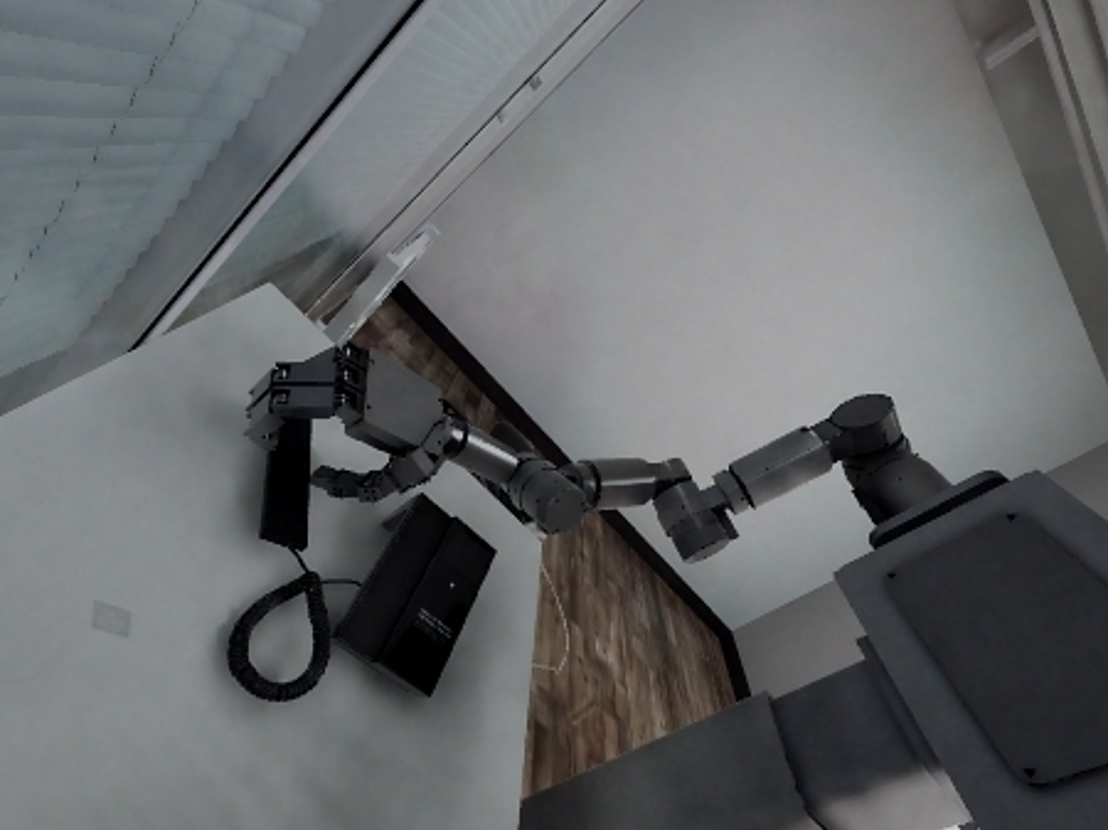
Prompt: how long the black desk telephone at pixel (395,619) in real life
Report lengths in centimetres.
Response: 19.4

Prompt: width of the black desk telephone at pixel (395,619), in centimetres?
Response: 12.4

